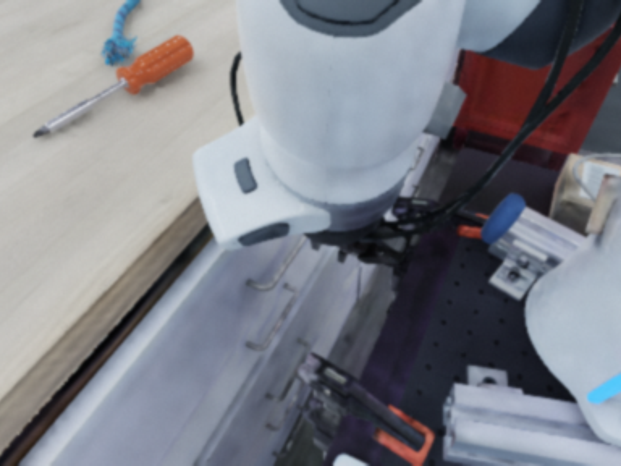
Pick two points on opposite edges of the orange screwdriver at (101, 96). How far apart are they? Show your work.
Actual size ≈ 18.4 cm
Edges: (35, 137), (188, 43)
Size in pixels = √((188 − 35)² + (137 − 43)²) = 180 px
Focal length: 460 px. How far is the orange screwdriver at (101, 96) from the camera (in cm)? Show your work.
Depth = focal length × actual size / size in pixels = 460 × 18.4 / 180 = 47.0 cm
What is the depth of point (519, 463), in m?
0.340
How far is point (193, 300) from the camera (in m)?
0.385
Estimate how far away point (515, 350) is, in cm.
42.3
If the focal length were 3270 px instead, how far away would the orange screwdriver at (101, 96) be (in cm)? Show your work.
Depth = focal length × actual size / size in pixels = 3270 × 18.4 / 180 = 334.3 cm
